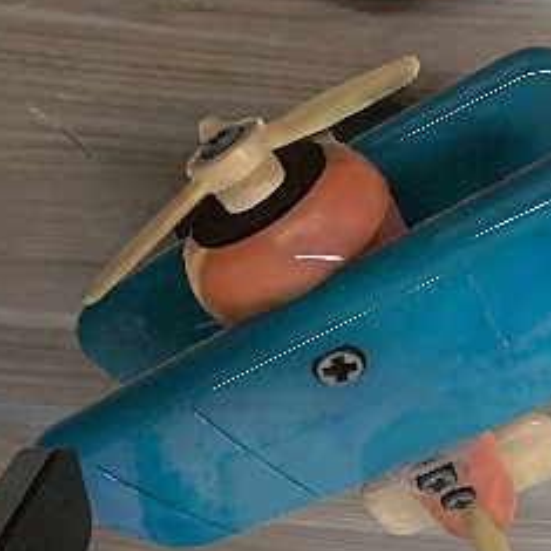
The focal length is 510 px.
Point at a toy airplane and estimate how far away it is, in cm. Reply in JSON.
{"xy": [338, 277], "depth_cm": 14.9}
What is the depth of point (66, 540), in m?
0.08
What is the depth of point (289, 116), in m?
0.15
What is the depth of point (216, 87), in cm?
26.8
